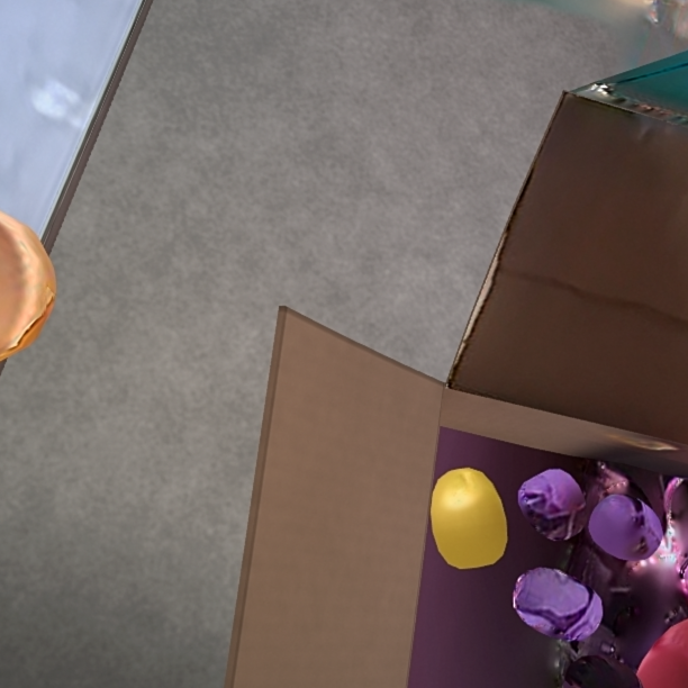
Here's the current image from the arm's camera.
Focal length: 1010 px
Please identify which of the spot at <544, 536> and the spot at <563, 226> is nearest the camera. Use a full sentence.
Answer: Between the spot at <544, 536> and the spot at <563, 226>, the one more in the foreground is the spot at <563, 226>.
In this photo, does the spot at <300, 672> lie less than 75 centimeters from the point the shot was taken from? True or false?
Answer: True.
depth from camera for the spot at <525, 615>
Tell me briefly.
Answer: The depth of the spot at <525, 615> is 53 centimeters.
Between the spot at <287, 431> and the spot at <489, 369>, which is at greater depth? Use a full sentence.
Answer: Between the spot at <489, 369> and the spot at <287, 431>, the one that lies farther from the camera is the spot at <489, 369>.
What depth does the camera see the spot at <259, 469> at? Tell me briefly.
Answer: The camera depth at the spot at <259, 469> is 36 centimeters.
